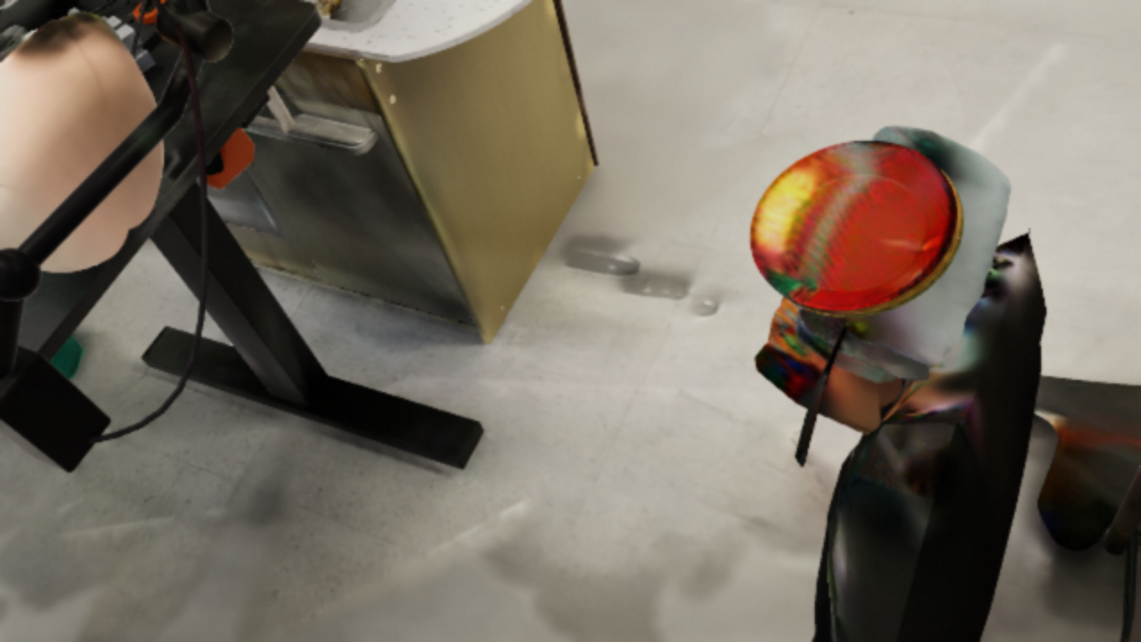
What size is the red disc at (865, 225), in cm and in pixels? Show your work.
True size ≈ 14.2 cm
Edges: (751, 225), (957, 225)
Size in the image = 957 − 751 = 206 px
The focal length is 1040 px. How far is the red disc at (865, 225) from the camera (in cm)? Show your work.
Distance = focal length × true size ÷ size in the image = 1040 × 14.2 ÷ 206 = 71.7 cm
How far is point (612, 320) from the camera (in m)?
1.587
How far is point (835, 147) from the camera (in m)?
0.764
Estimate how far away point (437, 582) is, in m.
1.383
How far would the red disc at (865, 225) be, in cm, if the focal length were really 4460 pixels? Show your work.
Distance = focal length × true size ÷ size in the image = 4460 × 14.2 ÷ 206 = 307.4 cm
